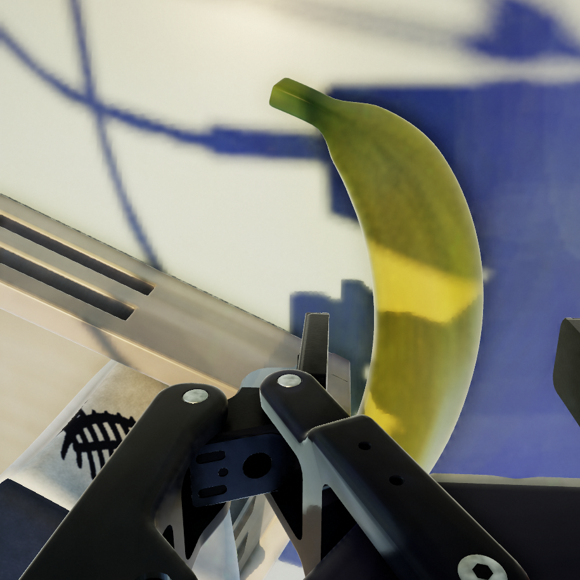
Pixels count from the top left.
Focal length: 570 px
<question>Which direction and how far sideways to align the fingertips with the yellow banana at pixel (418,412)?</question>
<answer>left: 3 millimetres</answer>
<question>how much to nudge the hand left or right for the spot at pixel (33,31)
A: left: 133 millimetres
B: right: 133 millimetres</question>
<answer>A</answer>
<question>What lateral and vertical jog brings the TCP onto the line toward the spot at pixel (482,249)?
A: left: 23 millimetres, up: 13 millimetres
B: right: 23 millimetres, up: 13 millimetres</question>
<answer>B</answer>
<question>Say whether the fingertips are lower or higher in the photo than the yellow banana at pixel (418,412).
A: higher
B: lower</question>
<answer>A</answer>
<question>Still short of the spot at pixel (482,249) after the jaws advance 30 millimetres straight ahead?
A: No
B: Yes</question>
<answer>B</answer>
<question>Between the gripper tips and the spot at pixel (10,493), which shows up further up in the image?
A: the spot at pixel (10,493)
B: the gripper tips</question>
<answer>B</answer>
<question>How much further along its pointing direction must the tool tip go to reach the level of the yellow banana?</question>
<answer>12 millimetres</answer>
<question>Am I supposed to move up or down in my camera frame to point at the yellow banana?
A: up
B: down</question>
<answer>B</answer>
